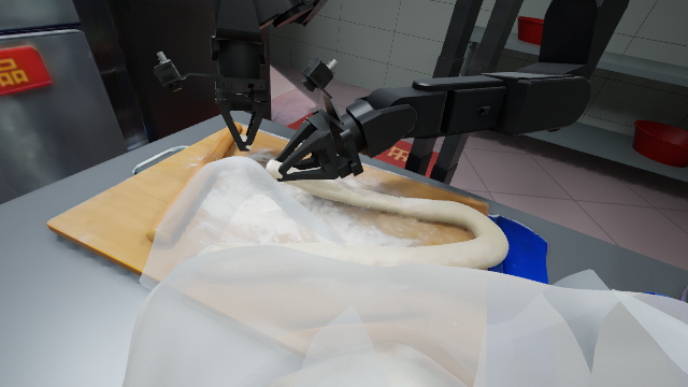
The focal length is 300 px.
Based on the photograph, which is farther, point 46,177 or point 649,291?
point 46,177

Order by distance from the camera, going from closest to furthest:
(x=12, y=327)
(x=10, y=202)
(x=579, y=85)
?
(x=12, y=327) → (x=10, y=202) → (x=579, y=85)

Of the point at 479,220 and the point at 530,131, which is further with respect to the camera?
the point at 530,131

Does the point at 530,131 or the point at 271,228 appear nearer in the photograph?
the point at 271,228

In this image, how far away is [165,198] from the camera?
1.326ft

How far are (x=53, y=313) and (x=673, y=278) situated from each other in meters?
0.758

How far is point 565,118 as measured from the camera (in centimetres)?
49.8

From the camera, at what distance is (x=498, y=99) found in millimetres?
459

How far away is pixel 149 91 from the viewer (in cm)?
101.5

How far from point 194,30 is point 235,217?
3.855 ft

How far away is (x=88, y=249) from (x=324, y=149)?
0.288 m

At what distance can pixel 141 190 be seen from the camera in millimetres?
410

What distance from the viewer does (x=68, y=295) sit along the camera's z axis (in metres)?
0.304

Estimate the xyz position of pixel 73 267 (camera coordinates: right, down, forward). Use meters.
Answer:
(-0.296, 0.081, 0.330)

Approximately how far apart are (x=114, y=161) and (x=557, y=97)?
2.322 ft

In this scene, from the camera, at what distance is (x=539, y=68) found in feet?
1.743

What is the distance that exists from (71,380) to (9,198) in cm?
91.1

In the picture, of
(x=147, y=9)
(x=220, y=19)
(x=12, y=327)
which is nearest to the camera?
(x=12, y=327)

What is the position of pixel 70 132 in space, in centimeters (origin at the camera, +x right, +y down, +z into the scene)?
(-81.3, -18.1, 89.4)

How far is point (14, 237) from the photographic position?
0.351 meters

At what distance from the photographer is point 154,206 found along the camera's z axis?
389 mm

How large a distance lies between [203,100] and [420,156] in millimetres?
1025

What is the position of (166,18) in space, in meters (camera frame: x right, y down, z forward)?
(-0.615, -0.604, 1.041)
